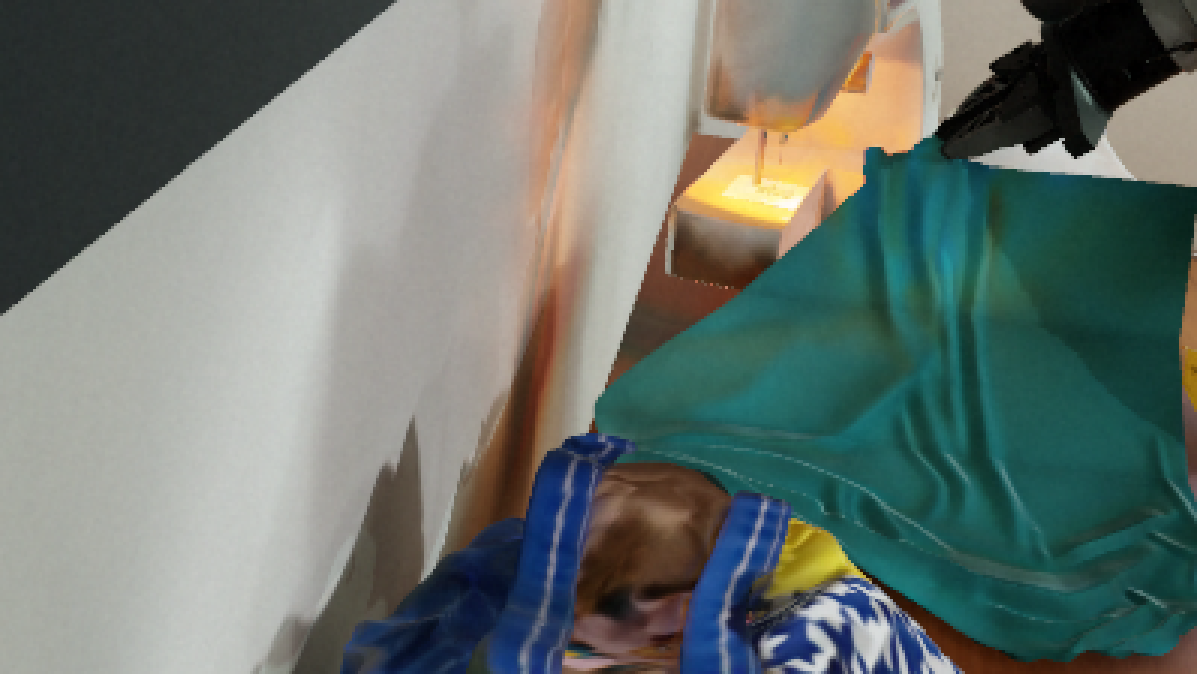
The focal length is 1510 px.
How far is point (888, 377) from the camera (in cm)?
101.7
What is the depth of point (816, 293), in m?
1.05
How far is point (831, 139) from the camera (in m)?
1.30
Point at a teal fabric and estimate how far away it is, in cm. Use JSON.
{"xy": [1042, 362], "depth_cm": 103.8}
